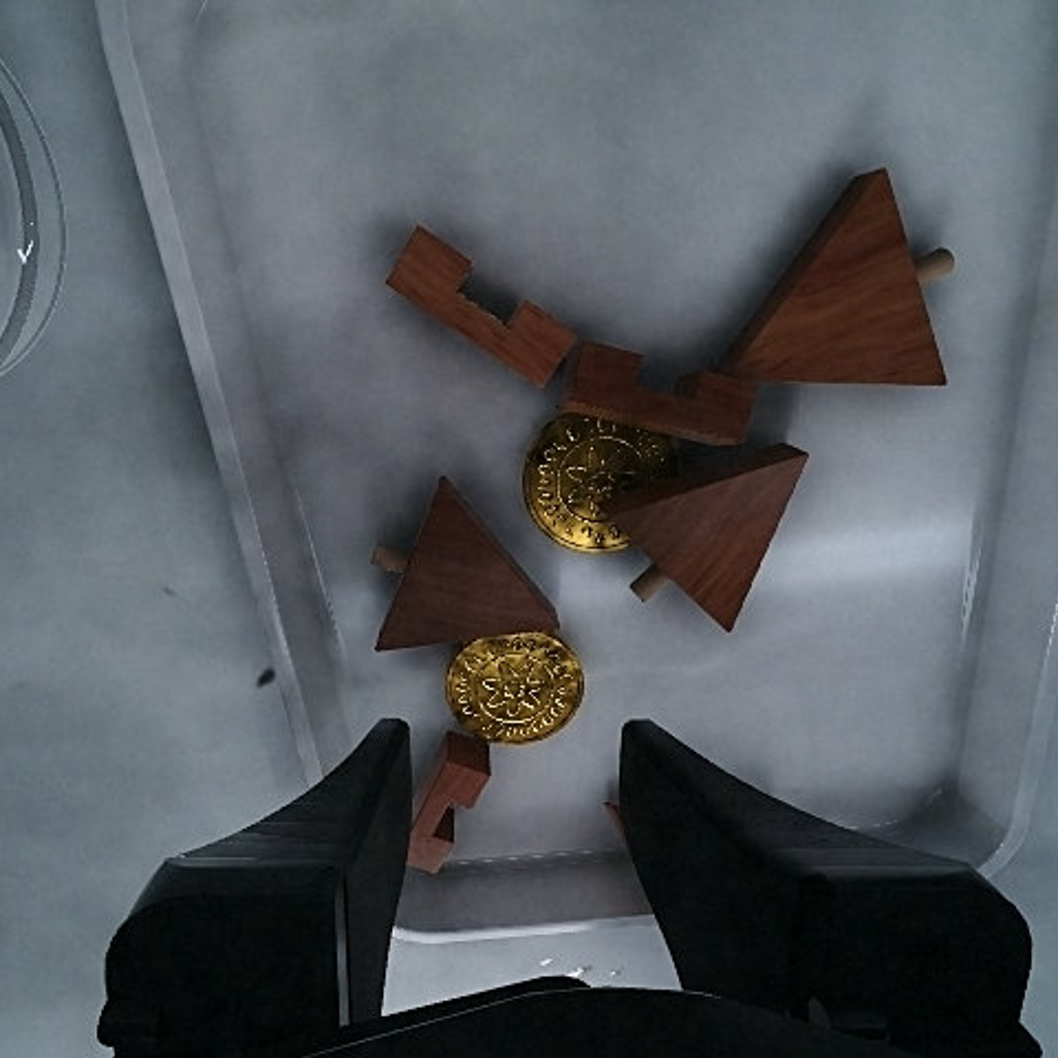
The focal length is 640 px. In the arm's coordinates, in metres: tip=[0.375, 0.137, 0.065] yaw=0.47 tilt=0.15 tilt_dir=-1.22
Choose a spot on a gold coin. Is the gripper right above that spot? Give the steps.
Gold coin: at (503, 671)
Where the gripper would land: (507, 696)
Offset right in the picture: about -0.001 m
Offset up in the picture: about 0.009 m
Picture right, in the arm's axes = (cos(yaw), sin(yaw)) = (cos(0.47), sin(0.47)) = (0.892, 0.453)
Picture up, in the arm's axes = (-sin(yaw), cos(yaw)) = (-0.453, 0.892)
Move = offset right * picture right + offset up * picture up = -0.001 * (0.892, 0.453) + 0.009 * (-0.453, 0.892) = (-0.005, 0.008) m
Goal = tip + move = (0.375, 0.137) + (-0.005, 0.008) = (0.370, 0.145) m
Distance to move = sqrt((-0.005)^2 + 0.008^2) = 0.009 m
Lined up (within 0.02 m)? 0.009 < 0.02, so yes
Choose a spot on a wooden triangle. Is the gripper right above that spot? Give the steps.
Wooden triangle: at (717, 560)
Where the gripper would land: (507, 696)
Offset right in the picture: about 0.044 m
Offset up in the picture: about 0.042 m
Picture right, in the arm's axes = (cos(yaw), sin(yaw)) = (cos(0.47), sin(0.47)) = (0.892, 0.453)
Picture up, in the arm's axes = (-sin(yaw), cos(yaw)) = (-0.453, 0.892)
Move = offset right * picture right + offset up * picture up = 0.044 * (0.892, 0.453) + 0.042 * (-0.453, 0.892) = (0.020, 0.057) m
Goal = tip + move = (0.375, 0.137) + (0.020, 0.057) = (0.395, 0.194) m
Distance to move = sqrt(0.020^2 + 0.057^2) = 0.060 m
Lined up (within 0.02 m)? 0.060 >= 0.02, so no
